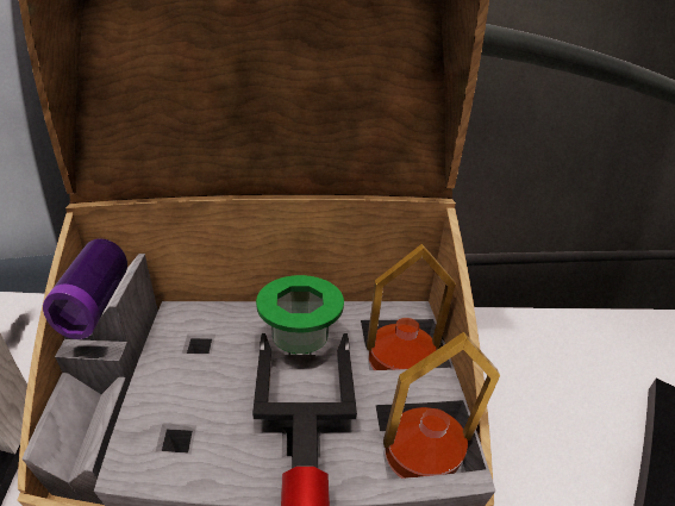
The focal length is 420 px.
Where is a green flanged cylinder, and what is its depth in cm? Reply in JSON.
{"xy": [305, 322], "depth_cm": 19.7}
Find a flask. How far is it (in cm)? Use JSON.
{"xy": [408, 454], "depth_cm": 17.0}
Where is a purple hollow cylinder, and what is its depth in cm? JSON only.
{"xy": [88, 276], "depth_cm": 19.0}
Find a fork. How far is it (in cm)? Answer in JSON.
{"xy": [301, 487], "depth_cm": 13.6}
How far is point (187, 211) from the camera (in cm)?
22.5
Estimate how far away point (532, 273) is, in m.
0.783
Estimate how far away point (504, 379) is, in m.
0.261
